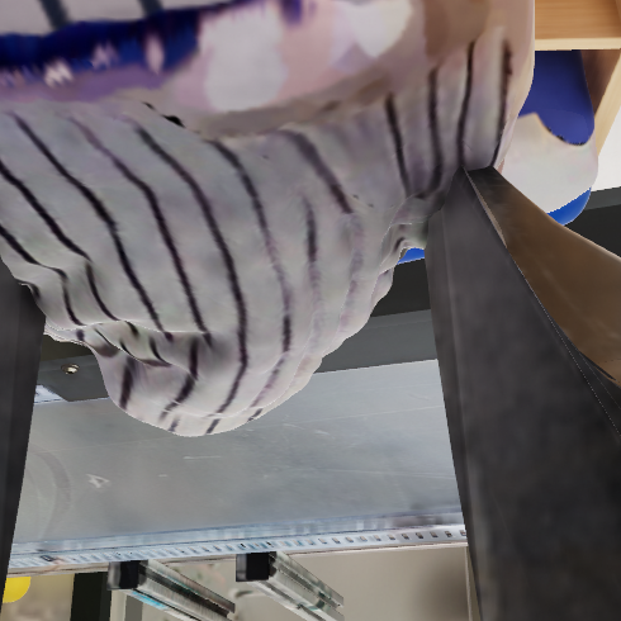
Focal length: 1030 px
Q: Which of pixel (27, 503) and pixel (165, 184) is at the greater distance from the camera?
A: pixel (27, 503)
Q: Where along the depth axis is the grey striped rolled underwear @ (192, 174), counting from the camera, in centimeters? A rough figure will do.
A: ~12 cm
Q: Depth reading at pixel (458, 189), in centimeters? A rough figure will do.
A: ~13 cm
